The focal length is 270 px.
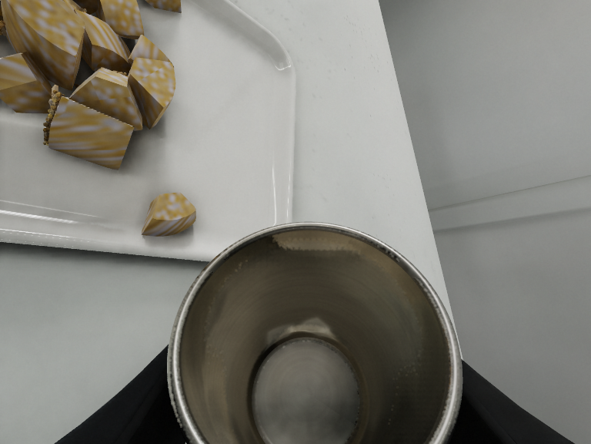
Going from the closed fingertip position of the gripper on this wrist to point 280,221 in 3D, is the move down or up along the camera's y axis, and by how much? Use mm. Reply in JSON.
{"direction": "up", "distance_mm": 52}

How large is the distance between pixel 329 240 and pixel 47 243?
117 millimetres

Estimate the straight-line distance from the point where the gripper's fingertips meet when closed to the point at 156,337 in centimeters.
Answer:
8.6

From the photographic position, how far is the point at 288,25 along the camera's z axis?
25.8 cm

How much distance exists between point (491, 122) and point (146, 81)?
2.612ft

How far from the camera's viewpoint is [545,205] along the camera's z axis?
60.9cm

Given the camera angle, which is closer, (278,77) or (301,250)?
(301,250)

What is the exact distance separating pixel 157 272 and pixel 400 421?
0.131 m

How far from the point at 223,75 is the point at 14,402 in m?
0.209

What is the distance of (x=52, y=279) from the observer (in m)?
0.119

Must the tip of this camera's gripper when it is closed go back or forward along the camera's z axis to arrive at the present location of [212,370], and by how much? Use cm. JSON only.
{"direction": "back", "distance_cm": 1.8}

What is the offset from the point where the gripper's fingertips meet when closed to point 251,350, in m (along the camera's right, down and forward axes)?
(-0.024, 0.006, 0.014)

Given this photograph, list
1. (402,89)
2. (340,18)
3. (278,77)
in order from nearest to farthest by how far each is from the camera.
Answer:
(278,77), (340,18), (402,89)

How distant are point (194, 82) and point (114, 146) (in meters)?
0.079

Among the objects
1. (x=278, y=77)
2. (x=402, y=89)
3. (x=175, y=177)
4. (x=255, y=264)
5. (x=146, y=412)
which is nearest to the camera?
(x=146, y=412)

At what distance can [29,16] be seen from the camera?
0.107 meters

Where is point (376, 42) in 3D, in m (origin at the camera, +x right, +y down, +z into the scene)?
(0.116, -0.255, 0.379)

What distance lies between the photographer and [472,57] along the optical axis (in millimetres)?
679

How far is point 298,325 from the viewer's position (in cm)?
12.9

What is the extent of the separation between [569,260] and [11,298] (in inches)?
34.33

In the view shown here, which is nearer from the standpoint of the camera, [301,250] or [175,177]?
[301,250]

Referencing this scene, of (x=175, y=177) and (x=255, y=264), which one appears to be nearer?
(x=255, y=264)

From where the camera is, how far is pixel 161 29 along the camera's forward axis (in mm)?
170

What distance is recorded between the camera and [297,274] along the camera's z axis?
0.347 ft

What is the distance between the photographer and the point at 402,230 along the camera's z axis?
328 mm

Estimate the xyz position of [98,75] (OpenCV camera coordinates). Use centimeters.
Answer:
(-8.7, -6.5, 11.8)

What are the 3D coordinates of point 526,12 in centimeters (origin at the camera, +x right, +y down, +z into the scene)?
(51.9, -46.9, 59.7)
